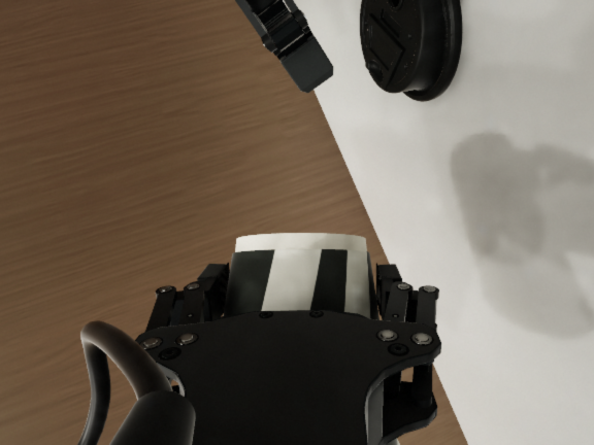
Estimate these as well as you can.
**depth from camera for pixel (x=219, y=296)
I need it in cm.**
18.1

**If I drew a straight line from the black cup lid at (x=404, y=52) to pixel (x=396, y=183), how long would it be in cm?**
13.8

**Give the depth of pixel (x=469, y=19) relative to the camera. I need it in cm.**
20.2

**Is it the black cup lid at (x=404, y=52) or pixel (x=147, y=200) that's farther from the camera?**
pixel (x=147, y=200)

